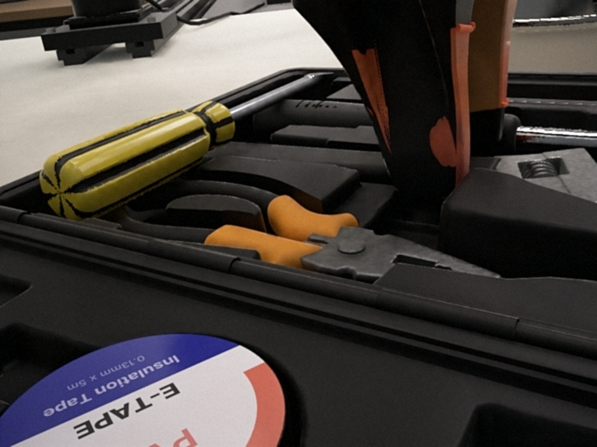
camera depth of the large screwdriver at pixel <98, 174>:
187 mm.
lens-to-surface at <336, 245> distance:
168 mm.
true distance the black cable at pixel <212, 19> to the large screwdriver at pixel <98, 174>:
714 mm.
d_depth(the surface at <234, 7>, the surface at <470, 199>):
950 mm.
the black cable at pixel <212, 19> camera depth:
844 mm.
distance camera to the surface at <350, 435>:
93 mm.
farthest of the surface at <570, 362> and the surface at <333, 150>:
The surface at <333, 150>.
